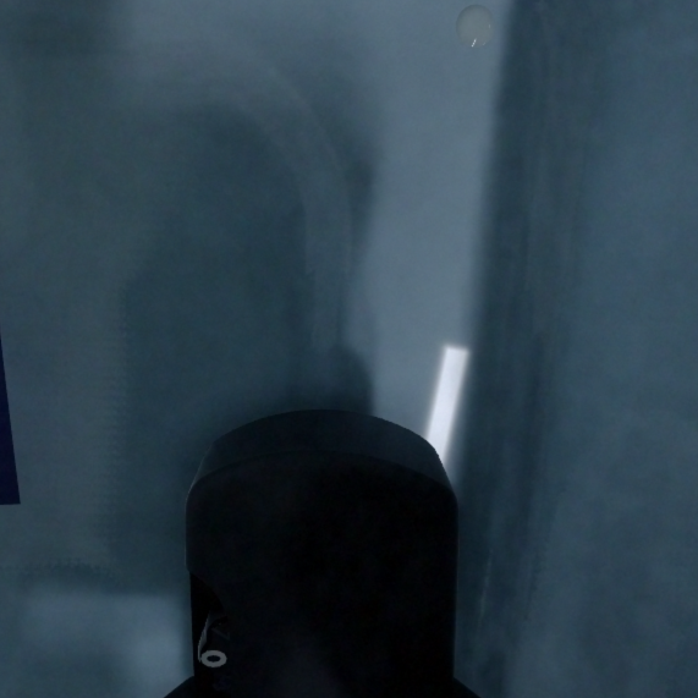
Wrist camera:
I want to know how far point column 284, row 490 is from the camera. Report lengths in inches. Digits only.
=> 2.3
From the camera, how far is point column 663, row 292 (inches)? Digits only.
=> 2.6
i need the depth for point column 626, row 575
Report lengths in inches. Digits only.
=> 2.9
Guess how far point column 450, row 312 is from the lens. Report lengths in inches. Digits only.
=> 3.5
